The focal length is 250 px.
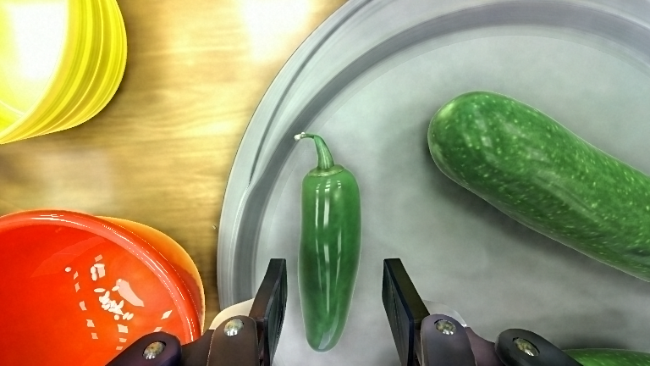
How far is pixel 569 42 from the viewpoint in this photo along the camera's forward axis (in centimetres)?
13.6

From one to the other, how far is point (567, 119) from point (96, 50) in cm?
23.7

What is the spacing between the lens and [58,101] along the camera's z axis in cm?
10.2

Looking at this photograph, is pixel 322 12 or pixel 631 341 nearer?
pixel 322 12

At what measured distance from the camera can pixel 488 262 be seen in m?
0.153

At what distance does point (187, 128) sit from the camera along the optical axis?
5.65 inches

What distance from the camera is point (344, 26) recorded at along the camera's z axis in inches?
5.03

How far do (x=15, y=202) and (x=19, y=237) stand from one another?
61 millimetres

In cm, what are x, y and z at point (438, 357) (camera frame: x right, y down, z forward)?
(2.8, 4.2, 6.2)

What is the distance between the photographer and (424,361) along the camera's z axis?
62 millimetres

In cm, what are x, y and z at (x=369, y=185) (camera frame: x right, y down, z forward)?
(2.6, 0.1, 14.6)

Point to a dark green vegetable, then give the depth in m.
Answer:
(333, 199), 0.115 m

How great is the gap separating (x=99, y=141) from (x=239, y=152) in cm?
8.5

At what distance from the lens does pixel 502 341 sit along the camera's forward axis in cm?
6.5

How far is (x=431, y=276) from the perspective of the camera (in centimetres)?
15.4

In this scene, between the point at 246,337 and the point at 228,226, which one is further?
the point at 228,226

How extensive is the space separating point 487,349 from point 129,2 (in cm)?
21.6

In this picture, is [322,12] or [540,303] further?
[540,303]

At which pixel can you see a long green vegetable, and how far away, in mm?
(518,151), 99 mm
